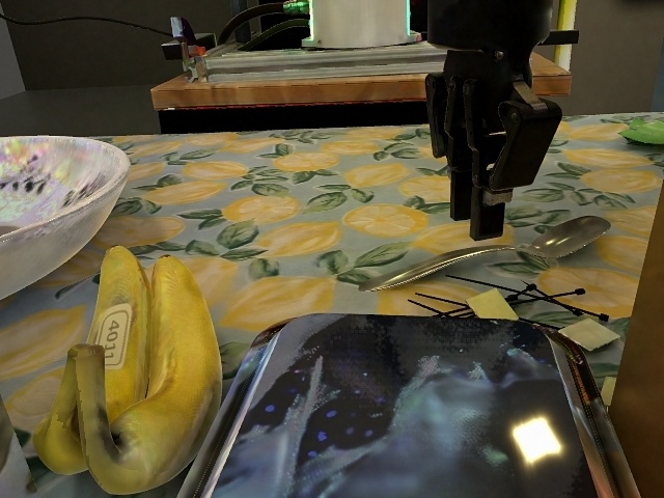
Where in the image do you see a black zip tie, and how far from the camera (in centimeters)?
[601, 315], 33.5 centimeters

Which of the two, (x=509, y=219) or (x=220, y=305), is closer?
(x=220, y=305)

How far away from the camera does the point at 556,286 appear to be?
0.384m

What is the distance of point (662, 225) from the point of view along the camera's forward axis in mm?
200

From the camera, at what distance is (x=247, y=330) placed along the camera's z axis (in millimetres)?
360

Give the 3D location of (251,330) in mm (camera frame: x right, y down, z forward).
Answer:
(-50, 51, 360)

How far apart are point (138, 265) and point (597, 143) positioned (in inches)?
22.45

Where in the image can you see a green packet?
[641,132]

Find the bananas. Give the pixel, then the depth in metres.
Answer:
(137, 448), 0.202 metres

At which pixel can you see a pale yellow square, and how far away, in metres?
(583, 332), 0.323 metres

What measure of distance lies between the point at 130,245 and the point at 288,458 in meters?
0.351

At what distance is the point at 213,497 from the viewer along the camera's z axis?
0.569 ft

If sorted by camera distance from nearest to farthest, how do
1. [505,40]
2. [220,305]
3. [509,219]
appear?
1. [505,40]
2. [220,305]
3. [509,219]

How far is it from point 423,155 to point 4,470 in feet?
1.831

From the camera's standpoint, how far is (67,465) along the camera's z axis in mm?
211

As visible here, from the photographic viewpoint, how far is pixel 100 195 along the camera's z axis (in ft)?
1.313

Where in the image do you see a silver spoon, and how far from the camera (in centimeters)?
(565, 236), 43.8 centimeters

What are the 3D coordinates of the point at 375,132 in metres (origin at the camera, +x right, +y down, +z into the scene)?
(0.060, -0.163, 0.799)

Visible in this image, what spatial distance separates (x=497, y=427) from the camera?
19.6cm

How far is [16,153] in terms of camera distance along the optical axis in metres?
0.576

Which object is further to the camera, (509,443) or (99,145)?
(99,145)

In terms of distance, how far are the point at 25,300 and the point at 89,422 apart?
0.845 ft
